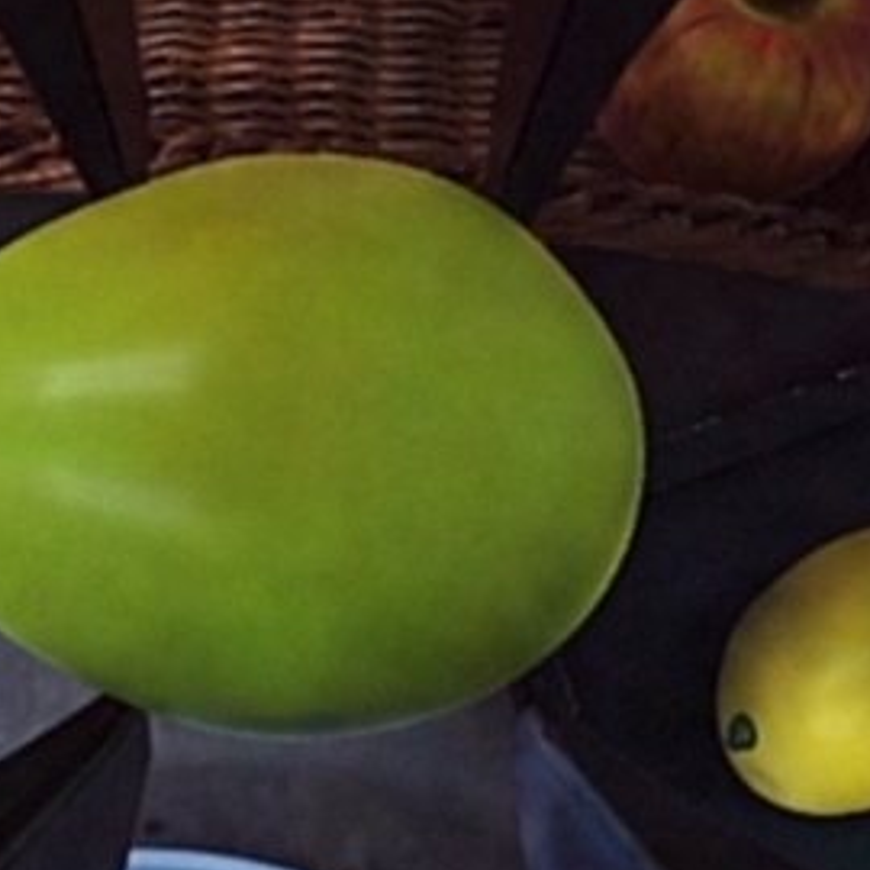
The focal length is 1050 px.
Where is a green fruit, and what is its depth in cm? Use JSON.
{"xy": [153, 484], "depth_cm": 9.4}
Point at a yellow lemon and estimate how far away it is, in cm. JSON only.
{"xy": [803, 678], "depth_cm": 18.5}
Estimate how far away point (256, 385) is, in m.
0.093
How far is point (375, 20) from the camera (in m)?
0.252
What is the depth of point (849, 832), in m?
0.227
